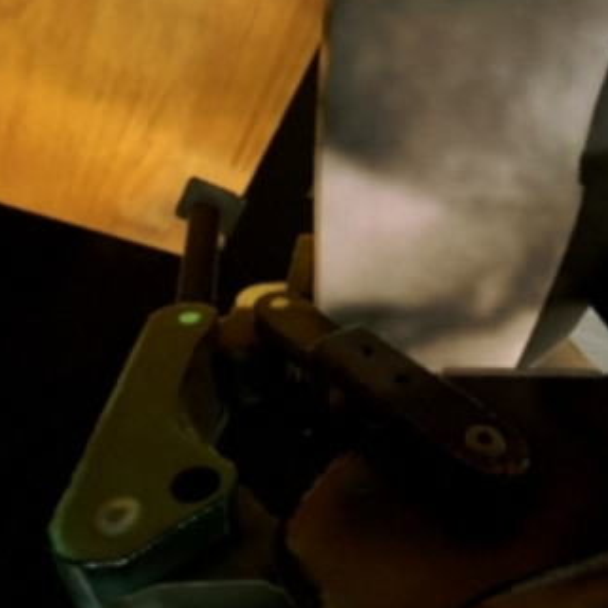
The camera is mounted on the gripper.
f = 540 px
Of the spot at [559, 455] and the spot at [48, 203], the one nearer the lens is the spot at [559, 455].
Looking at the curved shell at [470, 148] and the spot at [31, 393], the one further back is the spot at [31, 393].
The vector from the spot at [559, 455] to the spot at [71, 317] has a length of 47.3 centimetres.
